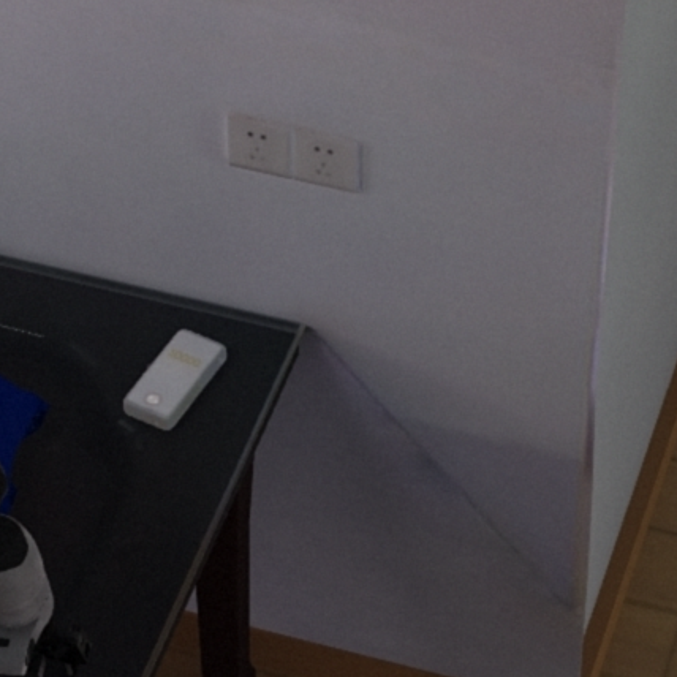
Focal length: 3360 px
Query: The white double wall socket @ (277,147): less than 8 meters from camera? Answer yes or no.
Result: Yes
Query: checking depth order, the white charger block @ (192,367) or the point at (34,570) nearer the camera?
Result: In the depth comparison of the white charger block @ (192,367) and the point at (34,570), the closer one is the point at (34,570).
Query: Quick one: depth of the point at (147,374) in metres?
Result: The camera is separated from the point at (147,374) by 4.37 meters.
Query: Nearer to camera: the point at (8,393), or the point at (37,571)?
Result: In the depth comparison of the point at (8,393) and the point at (37,571), the closer one is the point at (37,571).
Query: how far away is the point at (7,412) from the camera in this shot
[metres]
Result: The distance from the camera to the point at (7,412) is 4.31 meters.
